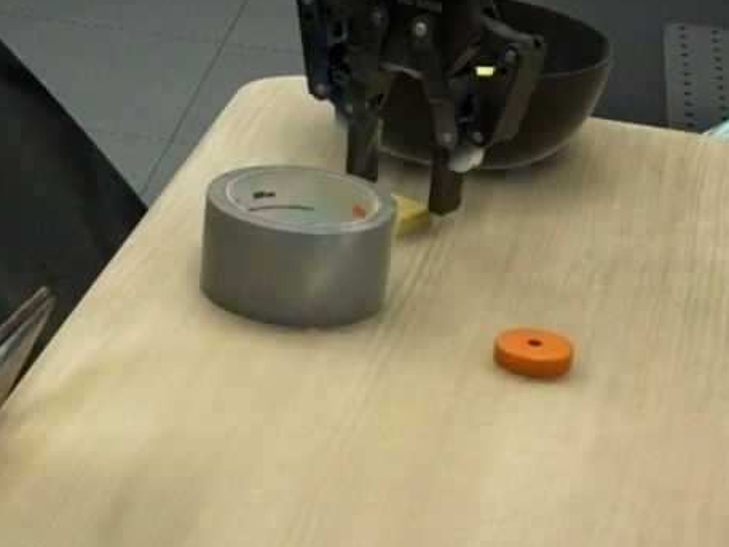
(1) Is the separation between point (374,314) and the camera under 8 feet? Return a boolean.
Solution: true
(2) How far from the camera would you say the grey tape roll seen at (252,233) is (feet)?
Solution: 4.2
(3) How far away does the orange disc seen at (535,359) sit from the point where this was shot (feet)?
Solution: 4.2
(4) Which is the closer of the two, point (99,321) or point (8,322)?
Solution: point (8,322)
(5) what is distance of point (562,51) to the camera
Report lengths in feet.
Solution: 5.3
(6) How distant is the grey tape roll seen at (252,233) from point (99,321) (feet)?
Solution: 0.3
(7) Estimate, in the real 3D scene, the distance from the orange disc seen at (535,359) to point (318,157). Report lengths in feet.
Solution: 1.0
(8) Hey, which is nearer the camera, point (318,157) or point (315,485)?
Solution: point (315,485)
